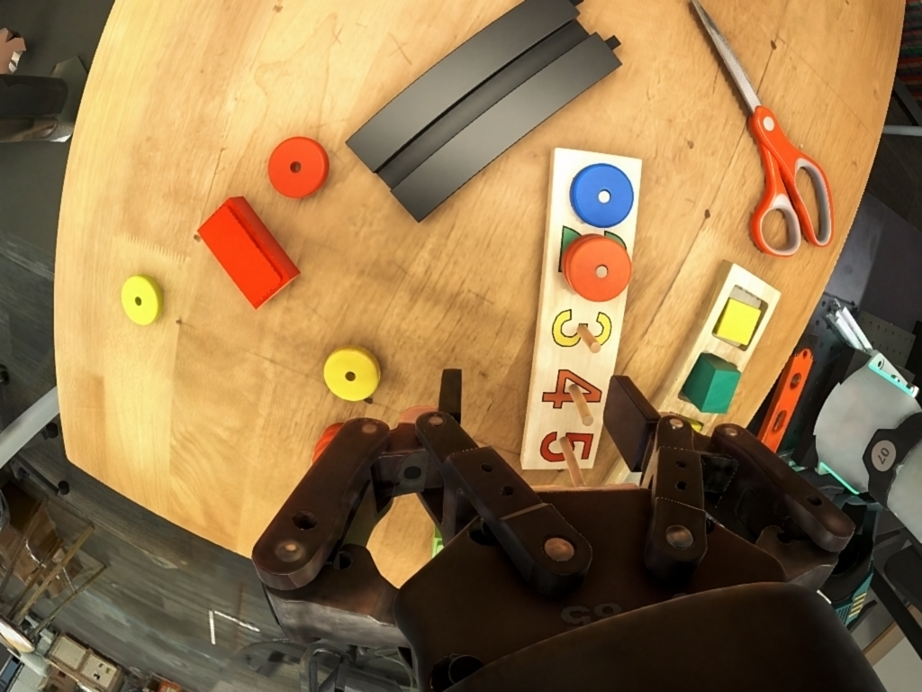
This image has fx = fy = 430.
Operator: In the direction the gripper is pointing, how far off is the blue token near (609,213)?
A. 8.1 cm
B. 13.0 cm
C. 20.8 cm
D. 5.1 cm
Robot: A.
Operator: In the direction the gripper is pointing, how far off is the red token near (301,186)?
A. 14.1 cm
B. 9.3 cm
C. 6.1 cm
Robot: B.
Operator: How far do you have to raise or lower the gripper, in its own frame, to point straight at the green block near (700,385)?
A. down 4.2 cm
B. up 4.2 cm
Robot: A.
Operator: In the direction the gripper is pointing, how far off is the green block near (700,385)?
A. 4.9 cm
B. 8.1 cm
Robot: B.
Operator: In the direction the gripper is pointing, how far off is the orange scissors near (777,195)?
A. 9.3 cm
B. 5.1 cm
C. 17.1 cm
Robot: A.
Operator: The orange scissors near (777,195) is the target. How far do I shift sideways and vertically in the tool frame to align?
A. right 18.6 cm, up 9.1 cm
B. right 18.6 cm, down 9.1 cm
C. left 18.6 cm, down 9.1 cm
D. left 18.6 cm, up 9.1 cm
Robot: A.
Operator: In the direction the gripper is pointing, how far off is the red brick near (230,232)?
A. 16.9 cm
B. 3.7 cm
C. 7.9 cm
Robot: C.
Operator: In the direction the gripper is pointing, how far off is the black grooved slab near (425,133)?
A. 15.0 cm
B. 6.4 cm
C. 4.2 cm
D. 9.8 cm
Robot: D.
